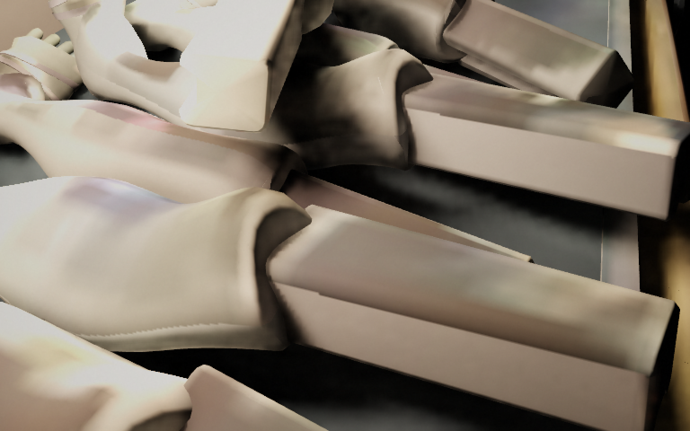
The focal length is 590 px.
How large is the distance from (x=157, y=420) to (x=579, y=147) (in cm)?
11.3

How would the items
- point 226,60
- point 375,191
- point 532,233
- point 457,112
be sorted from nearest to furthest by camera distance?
point 226,60 → point 457,112 → point 532,233 → point 375,191

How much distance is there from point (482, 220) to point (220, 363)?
9.1 cm

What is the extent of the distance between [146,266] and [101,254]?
0.048 feet

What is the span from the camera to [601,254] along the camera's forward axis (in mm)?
172

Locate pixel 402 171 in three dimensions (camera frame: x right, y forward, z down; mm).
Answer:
(21, 214, -16)

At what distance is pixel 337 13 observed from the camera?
29.1 centimetres

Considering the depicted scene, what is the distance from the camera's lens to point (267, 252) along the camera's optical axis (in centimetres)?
12.2

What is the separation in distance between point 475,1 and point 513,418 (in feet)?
0.532

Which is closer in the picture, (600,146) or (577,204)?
(600,146)

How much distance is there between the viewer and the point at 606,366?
0.310ft

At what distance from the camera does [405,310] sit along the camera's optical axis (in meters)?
0.108

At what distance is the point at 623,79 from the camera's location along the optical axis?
0.191 m

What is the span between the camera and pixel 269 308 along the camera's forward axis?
11.9 centimetres

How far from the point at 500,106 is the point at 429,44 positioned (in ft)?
0.321

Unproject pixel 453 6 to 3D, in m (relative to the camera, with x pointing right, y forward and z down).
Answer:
(0.042, 0.231, -0.081)

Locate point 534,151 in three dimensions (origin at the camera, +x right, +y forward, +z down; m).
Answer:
(0.049, 0.152, -0.016)

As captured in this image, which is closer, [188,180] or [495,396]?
[495,396]

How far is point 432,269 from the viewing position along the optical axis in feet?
0.373

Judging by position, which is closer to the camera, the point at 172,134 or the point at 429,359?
the point at 429,359

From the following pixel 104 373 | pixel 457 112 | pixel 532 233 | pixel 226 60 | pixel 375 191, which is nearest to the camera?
pixel 104 373

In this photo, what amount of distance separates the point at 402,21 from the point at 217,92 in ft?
0.450

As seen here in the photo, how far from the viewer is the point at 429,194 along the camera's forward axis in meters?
0.202
